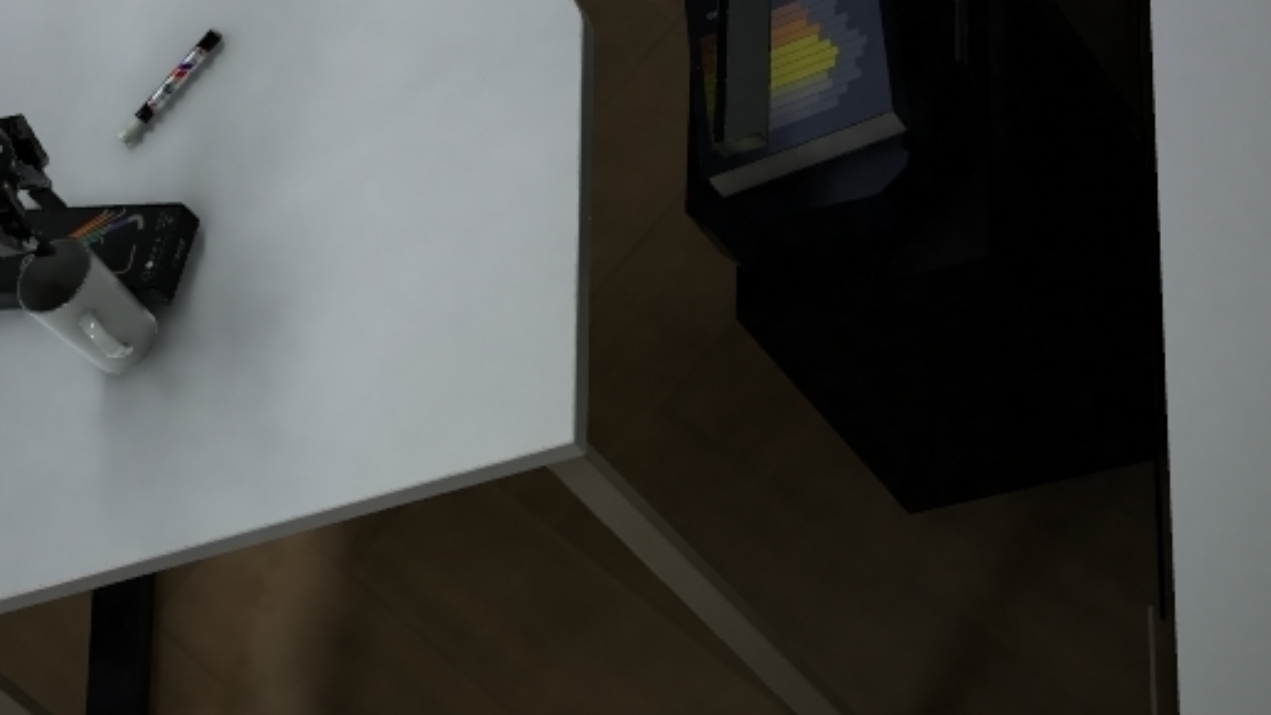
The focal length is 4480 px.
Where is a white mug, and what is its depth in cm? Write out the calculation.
Location: (82, 309)
Edge pixels: (59, 336), (117, 277)
Size in pixels = √((117 − 59)² + (336 − 277)²) = 83 px
Real size ≈ 7.8 cm
Depth = focal length × real size / size in pixels = 4480 × 7.8 / 83 = 421.0 cm
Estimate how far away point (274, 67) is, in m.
4.394
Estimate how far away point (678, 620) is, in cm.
471.3
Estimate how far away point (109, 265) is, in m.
4.320
